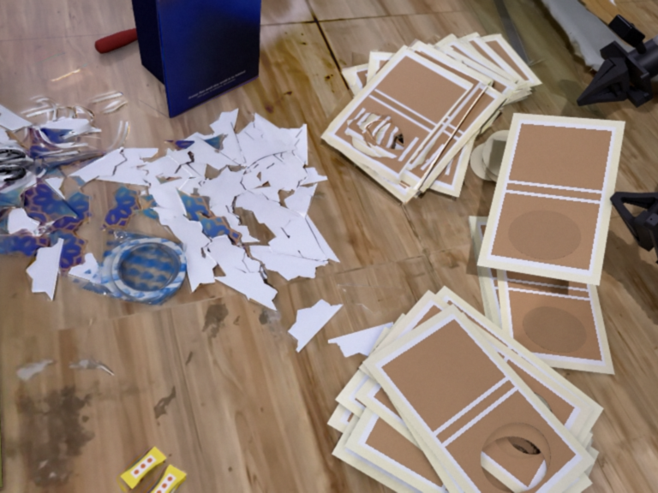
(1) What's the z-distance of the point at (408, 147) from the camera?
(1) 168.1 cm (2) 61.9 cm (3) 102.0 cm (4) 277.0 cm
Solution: 3
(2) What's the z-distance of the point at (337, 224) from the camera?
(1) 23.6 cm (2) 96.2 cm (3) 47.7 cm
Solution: 2
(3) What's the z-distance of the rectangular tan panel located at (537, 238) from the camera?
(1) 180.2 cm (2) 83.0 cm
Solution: 2
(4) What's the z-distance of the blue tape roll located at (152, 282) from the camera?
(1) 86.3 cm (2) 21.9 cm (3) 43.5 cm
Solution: 1
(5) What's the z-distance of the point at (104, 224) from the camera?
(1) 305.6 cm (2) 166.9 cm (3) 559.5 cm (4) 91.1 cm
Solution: 4
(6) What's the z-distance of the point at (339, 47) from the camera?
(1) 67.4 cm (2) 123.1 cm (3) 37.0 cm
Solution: 2
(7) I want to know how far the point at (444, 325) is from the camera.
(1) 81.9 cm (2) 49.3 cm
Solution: 1
